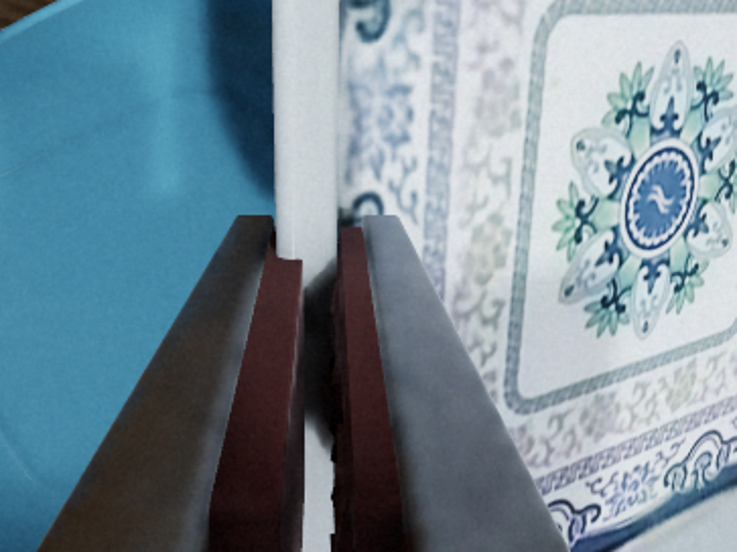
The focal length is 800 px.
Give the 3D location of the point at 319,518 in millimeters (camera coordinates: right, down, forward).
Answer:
(-5, 22, 73)

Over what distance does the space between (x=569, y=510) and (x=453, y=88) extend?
2.95 inches

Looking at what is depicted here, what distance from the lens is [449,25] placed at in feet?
0.294

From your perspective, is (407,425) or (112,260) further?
(112,260)

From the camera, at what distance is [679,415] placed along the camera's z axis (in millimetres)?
143

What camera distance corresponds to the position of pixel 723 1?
11.7 centimetres

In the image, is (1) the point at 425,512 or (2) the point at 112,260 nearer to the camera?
(1) the point at 425,512

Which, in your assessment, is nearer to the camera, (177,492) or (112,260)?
(177,492)

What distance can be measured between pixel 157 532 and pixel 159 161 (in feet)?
0.464

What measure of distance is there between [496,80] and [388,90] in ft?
0.053

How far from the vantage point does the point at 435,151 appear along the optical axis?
9.4 centimetres

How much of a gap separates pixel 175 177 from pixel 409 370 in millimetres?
132

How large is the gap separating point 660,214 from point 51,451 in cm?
13.1

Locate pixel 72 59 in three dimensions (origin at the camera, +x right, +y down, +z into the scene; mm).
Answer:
(-54, -40, 142)

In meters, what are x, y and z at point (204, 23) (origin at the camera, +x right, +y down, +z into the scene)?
(-0.033, -0.050, 0.155)

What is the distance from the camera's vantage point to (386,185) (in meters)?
0.091

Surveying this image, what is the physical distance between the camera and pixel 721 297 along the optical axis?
0.459 ft

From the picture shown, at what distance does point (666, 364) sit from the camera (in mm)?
136

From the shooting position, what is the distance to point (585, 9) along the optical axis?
101 mm

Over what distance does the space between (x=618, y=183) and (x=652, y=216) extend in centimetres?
1.1

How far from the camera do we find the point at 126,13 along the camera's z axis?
0.140 metres
